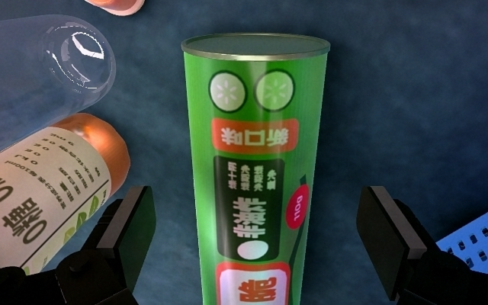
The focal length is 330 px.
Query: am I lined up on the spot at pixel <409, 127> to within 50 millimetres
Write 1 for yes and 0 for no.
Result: 0
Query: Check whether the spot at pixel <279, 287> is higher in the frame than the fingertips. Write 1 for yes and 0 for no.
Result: 0.
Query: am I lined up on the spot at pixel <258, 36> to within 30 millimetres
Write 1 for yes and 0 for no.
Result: 0
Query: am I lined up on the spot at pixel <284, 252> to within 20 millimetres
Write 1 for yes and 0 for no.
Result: 0
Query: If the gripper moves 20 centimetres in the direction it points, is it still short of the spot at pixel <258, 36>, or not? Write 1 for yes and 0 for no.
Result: 0
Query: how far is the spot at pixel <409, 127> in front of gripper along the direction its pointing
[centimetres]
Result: About 6.4 centimetres.
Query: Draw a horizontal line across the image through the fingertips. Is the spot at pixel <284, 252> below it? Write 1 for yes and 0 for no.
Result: 1.
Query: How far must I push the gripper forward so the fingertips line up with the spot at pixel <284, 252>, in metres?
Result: 0.016 metres from the fingertips.
